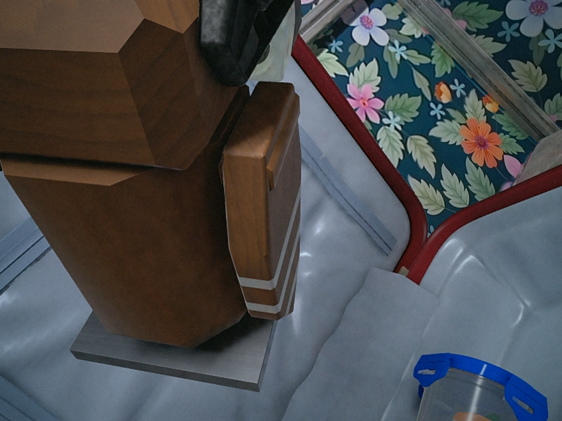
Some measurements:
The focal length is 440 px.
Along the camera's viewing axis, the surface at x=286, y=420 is 36.2 cm out.
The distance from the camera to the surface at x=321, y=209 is 44.0 cm.
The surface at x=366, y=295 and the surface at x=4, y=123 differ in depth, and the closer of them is the surface at x=4, y=123.
